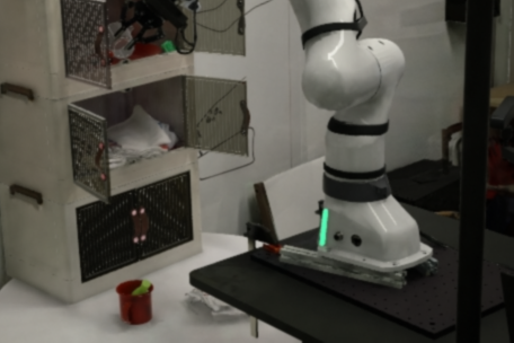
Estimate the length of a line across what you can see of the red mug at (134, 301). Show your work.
Real span ≈ 11.6 cm
Edge pixels: (134, 279), (134, 324)
Span in pixels = 324 − 279 = 45 px
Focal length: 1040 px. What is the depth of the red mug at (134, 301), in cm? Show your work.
Depth = focal length × real span ÷ span in pixels = 1040 × 11.6 ÷ 45 = 268.1 cm
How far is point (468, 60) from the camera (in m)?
1.39
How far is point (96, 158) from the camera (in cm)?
238.6
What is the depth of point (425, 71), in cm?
397.9
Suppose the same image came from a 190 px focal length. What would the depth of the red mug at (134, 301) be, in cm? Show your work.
Depth = focal length × real span ÷ span in pixels = 190 × 11.6 ÷ 45 = 49.0 cm
